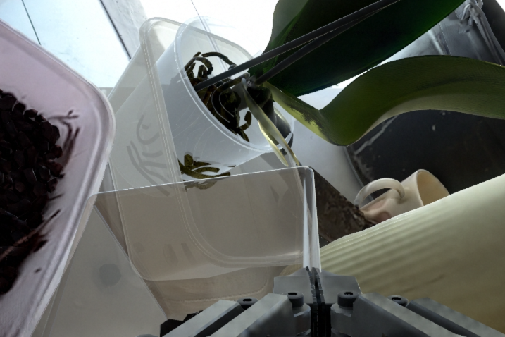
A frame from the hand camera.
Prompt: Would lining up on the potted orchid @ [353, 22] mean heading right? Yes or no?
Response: yes

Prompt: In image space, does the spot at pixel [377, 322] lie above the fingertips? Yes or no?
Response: No.

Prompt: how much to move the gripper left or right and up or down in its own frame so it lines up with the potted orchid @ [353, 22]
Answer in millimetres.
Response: The gripper should go 33 millimetres right and 118 millimetres up.

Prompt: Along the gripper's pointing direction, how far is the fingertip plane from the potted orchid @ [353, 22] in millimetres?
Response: Around 124 millimetres to go.

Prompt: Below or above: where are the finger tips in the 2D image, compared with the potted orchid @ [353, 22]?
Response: The finger tips appear below the potted orchid @ [353, 22] in the 2D image.

